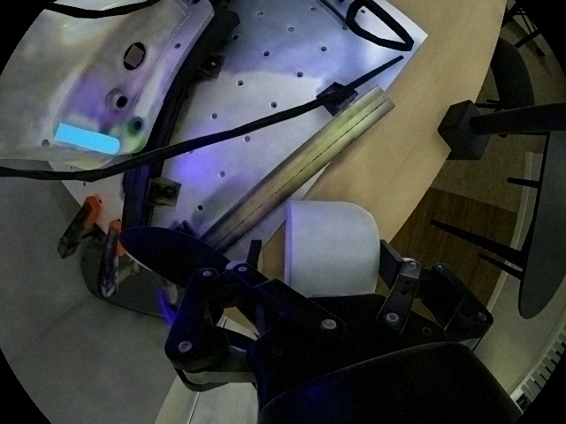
Need the camera-distance difference: the spot at pixel 220,409 minus the spot at pixel 138,71. I need it in centimetres. Reply in plain English.
Answer: It's 50.5 cm deeper.
Can you tell if the black chair near 503,104 is more than 36 cm away from the camera? Return a boolean.
Answer: true
Calculate the distance from the spot at pixel 146,86 to the black chair near 503,104. I need it in centimetres. Reply in plain English.
Answer: Around 135.5 cm, point to point.
Distance, the spot at pixel 110,348 to the spot at pixel 180,323? I need it in centimetres. Reply in plain English.
Answer: Approximately 72.8 cm.
